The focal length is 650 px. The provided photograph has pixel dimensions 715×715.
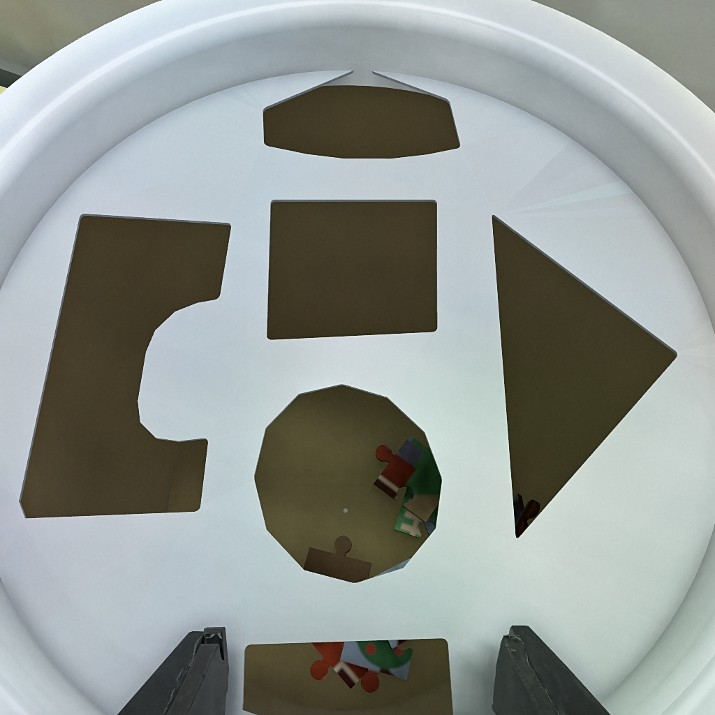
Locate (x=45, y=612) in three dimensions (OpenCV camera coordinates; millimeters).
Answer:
(-53, 44, 111)

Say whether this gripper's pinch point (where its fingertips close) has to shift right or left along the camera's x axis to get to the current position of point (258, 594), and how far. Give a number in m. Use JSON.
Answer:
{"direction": "left", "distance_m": 0.017}

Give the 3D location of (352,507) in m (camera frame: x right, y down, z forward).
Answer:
(-0.002, 0.073, 0.314)

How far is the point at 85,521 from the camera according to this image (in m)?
0.116

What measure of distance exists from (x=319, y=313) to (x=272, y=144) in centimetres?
12.0

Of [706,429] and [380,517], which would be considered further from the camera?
[380,517]

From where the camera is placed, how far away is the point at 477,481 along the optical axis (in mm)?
119

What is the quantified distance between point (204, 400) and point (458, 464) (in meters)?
0.050

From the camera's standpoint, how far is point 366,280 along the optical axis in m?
0.279

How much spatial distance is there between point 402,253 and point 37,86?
0.487 feet

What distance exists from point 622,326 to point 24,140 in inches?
6.34

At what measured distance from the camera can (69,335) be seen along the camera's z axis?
0.616ft

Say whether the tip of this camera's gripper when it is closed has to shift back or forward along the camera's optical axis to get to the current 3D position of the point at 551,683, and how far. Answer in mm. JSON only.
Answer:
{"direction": "back", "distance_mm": 17}

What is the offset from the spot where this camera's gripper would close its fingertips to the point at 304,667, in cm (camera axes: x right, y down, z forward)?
(-2.4, 9.3, 19.3)

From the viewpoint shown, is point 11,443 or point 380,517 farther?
point 380,517

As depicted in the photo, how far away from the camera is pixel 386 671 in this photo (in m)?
0.283

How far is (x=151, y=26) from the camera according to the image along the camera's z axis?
13.9 cm

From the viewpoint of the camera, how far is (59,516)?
0.181 meters

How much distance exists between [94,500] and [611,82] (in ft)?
0.632

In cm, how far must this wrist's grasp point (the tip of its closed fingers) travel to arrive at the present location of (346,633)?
1.4

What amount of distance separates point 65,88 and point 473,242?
9.0 centimetres

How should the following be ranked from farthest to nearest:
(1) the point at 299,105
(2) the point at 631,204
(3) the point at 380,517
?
(3) the point at 380,517
(1) the point at 299,105
(2) the point at 631,204

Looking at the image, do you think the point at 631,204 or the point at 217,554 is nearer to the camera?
the point at 217,554

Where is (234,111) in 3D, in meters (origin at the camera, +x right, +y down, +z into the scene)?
(-0.029, -0.057, 0.150)

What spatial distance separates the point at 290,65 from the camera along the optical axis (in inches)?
5.97

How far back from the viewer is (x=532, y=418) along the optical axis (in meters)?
0.279

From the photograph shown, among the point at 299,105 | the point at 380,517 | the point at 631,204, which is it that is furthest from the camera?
the point at 380,517
